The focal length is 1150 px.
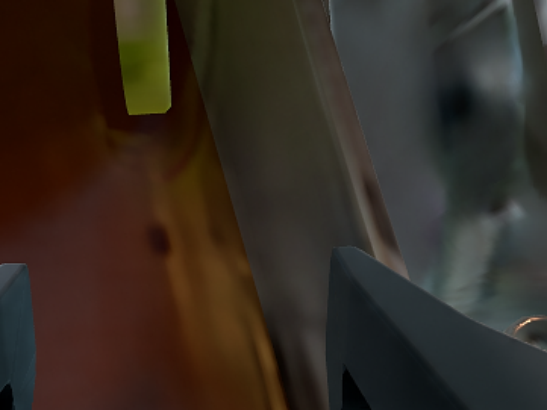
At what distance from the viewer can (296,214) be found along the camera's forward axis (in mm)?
294

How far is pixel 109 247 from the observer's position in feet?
0.885

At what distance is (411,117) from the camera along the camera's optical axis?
1.084 feet

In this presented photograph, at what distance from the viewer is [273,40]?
12.15 inches

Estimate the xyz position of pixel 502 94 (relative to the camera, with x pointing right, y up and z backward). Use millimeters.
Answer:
(60, 29, -304)

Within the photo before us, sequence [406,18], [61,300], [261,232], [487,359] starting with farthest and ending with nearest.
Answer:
1. [406,18]
2. [261,232]
3. [61,300]
4. [487,359]

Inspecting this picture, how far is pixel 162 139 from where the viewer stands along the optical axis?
299 mm

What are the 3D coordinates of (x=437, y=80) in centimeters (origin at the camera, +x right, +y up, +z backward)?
(4.6, 3.5, -32.5)

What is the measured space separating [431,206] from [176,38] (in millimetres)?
85

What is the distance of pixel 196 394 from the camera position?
10.48 inches

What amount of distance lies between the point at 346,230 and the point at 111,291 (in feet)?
0.199

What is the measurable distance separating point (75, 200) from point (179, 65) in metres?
0.064

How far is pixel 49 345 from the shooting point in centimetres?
24.5

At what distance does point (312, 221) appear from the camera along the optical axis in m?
0.291

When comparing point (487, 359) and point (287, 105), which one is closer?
point (487, 359)

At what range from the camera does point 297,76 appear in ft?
0.991

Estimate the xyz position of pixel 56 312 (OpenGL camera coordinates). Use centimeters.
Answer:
(-4.7, -2.4, -25.1)

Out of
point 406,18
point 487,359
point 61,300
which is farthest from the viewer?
point 406,18

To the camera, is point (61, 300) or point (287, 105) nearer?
point (61, 300)

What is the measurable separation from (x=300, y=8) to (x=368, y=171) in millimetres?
49

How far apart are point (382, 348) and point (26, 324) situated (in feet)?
0.155
